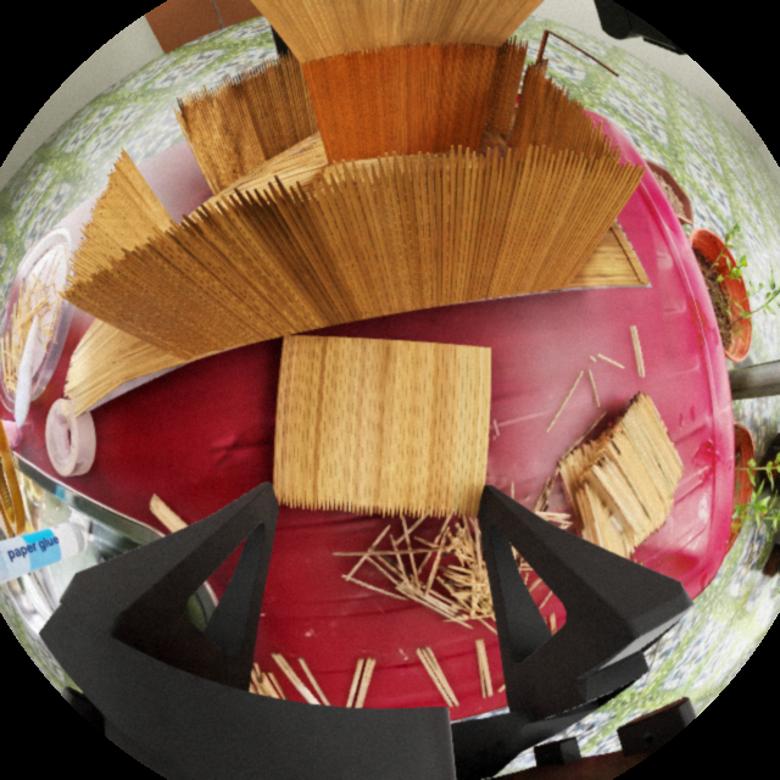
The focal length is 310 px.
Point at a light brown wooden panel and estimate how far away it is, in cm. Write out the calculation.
Position in the image: (356, 422)
Edges: (275, 421), (488, 434)
Apparent size = sqrt((488 - 275)^2 + (434 - 421)^2) = 213 px
True size ≈ 7.8 cm
Distance from the camera = focal length * true size / apparent size = 310 * 7.8 / 213 = 11.4 cm
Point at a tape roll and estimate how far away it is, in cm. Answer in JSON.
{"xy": [84, 445], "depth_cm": 11.2}
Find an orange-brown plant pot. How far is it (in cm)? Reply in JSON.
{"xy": [735, 329], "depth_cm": 45.5}
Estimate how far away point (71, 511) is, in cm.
11.4
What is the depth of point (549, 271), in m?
0.091
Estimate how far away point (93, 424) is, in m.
0.121
